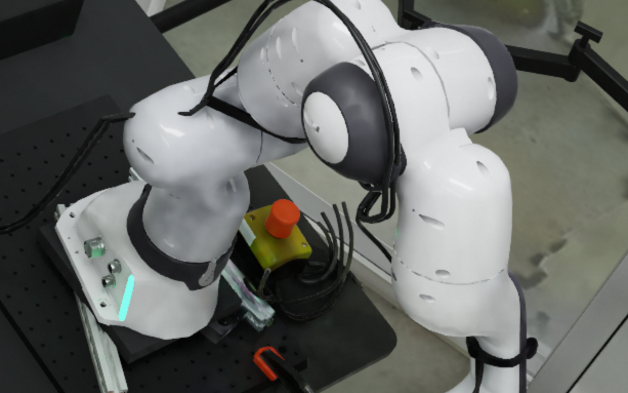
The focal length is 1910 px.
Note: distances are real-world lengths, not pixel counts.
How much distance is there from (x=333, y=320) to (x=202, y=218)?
38.9 centimetres

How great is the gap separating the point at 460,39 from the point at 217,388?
2.276 ft

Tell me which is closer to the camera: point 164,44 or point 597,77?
point 597,77

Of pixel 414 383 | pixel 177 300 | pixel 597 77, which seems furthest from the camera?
pixel 414 383

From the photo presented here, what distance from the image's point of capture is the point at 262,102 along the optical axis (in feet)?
6.296

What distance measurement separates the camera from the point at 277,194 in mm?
2550

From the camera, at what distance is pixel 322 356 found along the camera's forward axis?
2.414m

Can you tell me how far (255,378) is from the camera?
2348 mm

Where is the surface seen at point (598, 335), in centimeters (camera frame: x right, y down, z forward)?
(50.7, 24.6, 340.9)

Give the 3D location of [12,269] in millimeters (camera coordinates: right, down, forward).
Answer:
(-367, 89, 2333)

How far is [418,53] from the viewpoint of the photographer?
1.769m

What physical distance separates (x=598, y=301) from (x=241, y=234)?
3.591ft

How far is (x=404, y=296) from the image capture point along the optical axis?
71.49 inches

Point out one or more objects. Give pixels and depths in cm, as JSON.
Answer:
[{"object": "emergency stop button", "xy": [288, 217], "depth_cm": 240.3}]

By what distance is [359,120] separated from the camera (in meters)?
1.720

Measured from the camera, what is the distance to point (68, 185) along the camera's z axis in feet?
7.990

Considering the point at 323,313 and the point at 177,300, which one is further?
the point at 323,313

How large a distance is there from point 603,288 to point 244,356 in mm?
1141
